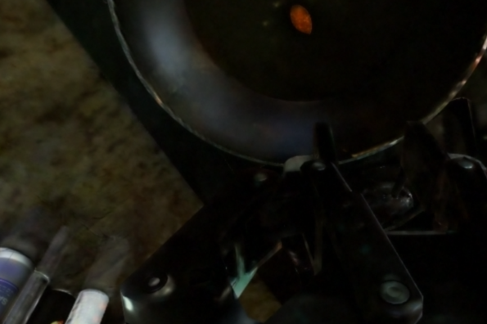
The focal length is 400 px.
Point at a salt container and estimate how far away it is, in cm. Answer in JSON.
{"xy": [1, 272], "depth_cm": 44.1}
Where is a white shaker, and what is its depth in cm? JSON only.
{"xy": [76, 323], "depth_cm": 47.4}
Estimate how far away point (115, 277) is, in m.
0.50
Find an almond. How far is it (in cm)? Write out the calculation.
Location: (299, 19)
Endpoints: (290, 8), (311, 29)
Span in pixels = sqrt((311 - 290)^2 + (29 - 8)^2) = 30 px
Actual span ≈ 1.7 cm
Depth = focal length * actual span / span in pixels = 400 * 1.7 / 30 = 22.7 cm
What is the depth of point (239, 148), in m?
0.26
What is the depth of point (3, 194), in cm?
41.0
